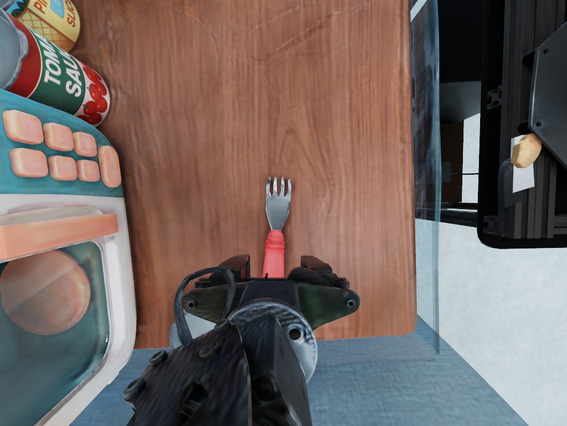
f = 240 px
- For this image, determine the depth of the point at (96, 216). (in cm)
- Approximately 18.7 cm.
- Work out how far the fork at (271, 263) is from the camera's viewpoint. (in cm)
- Close to 23.6 cm.
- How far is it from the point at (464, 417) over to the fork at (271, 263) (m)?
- Just about 0.268 m.
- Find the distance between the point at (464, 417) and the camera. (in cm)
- Estimated at 25.7 cm.
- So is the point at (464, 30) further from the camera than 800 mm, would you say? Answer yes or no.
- No.
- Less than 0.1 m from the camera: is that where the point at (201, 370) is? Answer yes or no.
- Yes.
